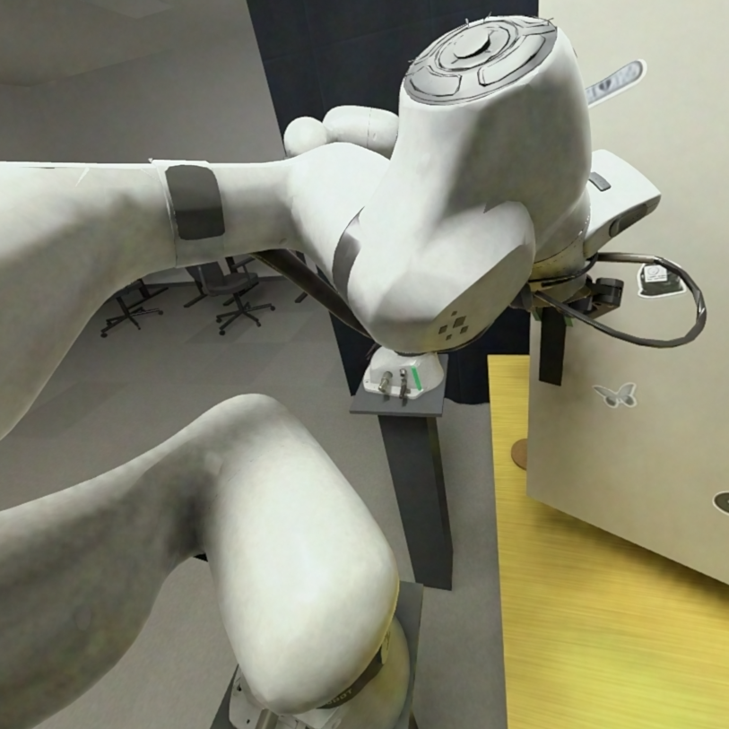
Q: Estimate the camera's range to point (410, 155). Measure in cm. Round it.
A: about 14 cm
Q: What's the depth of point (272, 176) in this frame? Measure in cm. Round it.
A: about 20 cm
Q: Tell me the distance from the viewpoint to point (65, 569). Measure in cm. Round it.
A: about 22 cm
